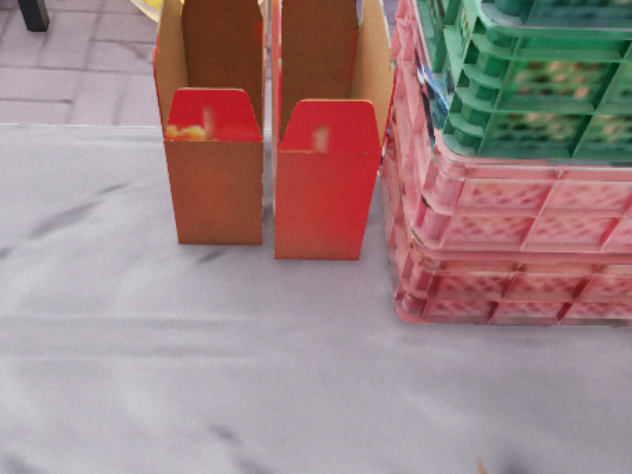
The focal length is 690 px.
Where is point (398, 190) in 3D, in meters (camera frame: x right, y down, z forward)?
(0.132, -0.075, 1.120)

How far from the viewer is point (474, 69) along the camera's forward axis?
719 millimetres

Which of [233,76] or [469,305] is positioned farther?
[233,76]

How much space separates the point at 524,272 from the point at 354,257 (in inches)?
11.38

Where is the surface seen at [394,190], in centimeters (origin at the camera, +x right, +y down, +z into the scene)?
(12.5, -7.5, 112.0)

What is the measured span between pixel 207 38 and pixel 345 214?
1.255 feet

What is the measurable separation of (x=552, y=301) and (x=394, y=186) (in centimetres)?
29.7

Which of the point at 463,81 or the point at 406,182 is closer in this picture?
the point at 463,81

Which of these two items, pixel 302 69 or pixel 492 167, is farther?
pixel 302 69

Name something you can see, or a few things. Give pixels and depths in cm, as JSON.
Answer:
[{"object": "open red cardboard box", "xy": [341, 165], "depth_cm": 96.1}, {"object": "open gift box", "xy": [215, 211], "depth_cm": 107.8}]

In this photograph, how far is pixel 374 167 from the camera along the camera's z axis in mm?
965

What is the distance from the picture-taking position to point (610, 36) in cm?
66.0

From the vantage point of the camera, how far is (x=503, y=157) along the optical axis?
791mm

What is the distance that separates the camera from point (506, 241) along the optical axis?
3.072 ft

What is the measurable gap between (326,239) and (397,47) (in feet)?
1.103

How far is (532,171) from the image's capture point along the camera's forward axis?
0.818 meters

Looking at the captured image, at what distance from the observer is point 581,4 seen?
2.136 ft

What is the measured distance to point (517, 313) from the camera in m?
1.071
